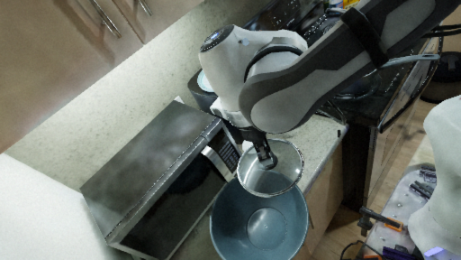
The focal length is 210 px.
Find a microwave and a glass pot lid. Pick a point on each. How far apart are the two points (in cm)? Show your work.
Microwave: pixel (166, 156), depth ~ 70.0 cm
Glass pot lid: pixel (286, 160), depth ~ 57.4 cm
Offset in the image plane ~ 36.3 cm
Depth offset = 70.0 - 57.4 = 12.6 cm
Distance = sqrt(offset in the image plane**2 + depth offset**2) = sqrt(36.3**2 + 12.6**2) = 38.4 cm
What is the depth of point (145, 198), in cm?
61.5
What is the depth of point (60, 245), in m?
0.487
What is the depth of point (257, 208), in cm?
75.4
